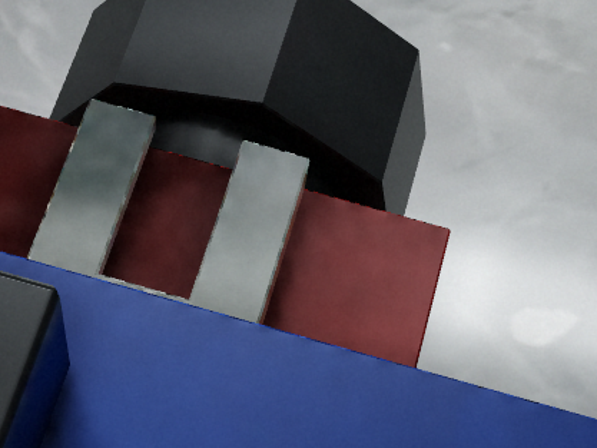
Depth of point (292, 113) from the viewer in inches? Just the number. 7.7
Depth of point (132, 342) from the viewer in inches? Just the number. 5.6
Depth of point (335, 400) from the viewer in inches? Just the number. 5.6
Depth of point (256, 312) from the viewer in inches? Just the number. 6.4
Depth of point (39, 73) from the viewer in inches? Just the number. 12.1
